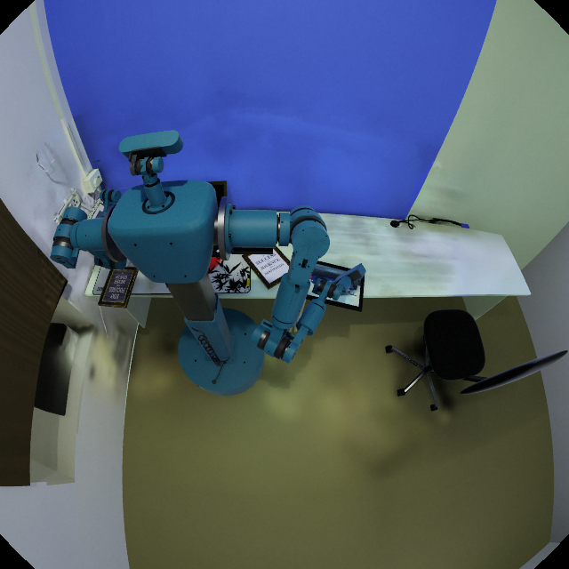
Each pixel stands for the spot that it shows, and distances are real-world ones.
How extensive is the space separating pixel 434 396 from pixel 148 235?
2045 millimetres

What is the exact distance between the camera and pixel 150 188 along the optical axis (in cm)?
52.5

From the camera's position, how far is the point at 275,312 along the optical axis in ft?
2.441

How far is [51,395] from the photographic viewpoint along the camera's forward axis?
0.872 metres

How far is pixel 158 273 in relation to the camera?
2.250 feet

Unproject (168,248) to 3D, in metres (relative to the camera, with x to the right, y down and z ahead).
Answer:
(-0.285, -0.089, 0.594)

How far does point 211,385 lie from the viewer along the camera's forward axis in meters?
1.429

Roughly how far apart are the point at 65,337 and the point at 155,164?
4.062 feet

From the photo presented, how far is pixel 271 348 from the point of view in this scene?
0.805 meters

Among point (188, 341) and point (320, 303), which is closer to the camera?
point (320, 303)

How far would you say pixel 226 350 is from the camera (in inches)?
54.87

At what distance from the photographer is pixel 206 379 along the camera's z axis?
1446mm

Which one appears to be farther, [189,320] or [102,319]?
[102,319]

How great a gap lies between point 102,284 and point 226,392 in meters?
0.962

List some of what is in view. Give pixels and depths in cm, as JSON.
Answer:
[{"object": "black office chair", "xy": [462, 341], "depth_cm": 142.0}]

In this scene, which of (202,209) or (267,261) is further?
(267,261)

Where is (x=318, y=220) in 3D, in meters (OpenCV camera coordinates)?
(0.089, -0.167, 0.657)

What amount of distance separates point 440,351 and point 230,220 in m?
1.452
